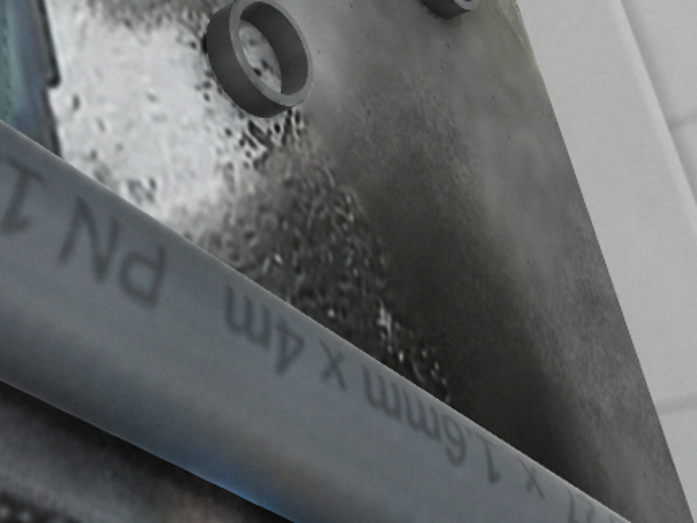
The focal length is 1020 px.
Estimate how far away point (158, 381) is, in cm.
11.8
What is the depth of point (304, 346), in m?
0.131
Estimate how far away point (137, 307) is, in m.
0.115
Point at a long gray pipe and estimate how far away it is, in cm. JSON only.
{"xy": [376, 452], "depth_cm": 13.6}
